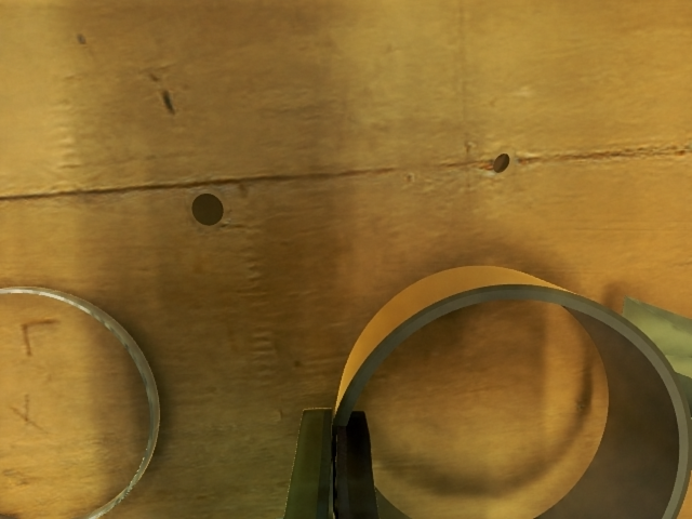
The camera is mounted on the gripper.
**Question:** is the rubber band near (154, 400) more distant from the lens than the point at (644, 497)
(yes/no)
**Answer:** Yes.

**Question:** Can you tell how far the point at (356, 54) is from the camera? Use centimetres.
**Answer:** 11 centimeters.

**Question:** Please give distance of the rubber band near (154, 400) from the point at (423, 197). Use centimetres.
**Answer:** 10 centimeters.

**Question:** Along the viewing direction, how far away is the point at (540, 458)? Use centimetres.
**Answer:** 12 centimeters.

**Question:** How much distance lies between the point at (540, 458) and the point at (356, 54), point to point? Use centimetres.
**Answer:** 14 centimeters.

